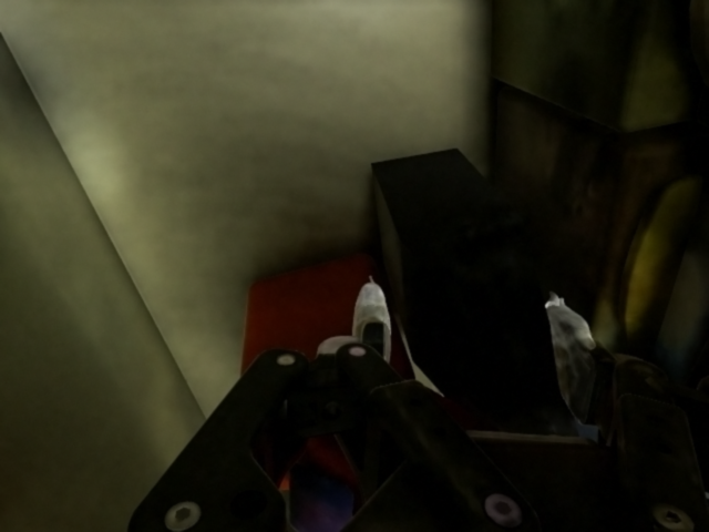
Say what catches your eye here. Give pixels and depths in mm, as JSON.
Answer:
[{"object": "black angular block", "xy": [475, 305], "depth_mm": 148}]

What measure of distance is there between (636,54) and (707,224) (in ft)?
0.185

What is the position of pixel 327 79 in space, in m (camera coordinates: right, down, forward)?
(-0.012, -0.084, 0.198)

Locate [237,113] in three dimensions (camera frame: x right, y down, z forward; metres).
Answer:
(-0.053, -0.069, 0.200)

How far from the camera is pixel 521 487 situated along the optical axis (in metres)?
0.079

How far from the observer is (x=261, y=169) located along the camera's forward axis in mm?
216

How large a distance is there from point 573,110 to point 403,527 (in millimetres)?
139

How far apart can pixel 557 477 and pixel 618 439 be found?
0.69 inches

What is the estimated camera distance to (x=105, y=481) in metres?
0.178

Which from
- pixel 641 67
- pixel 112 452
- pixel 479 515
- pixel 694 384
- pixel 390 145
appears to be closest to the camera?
pixel 479 515

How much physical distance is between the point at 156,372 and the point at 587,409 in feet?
0.693

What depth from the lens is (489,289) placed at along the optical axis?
0.150 metres

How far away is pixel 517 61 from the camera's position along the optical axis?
6.97 inches

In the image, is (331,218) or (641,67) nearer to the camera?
(641,67)

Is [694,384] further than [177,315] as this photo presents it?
No

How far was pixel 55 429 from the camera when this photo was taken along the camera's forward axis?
0.511 ft

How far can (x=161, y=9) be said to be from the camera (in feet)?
0.575

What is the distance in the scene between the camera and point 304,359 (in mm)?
113
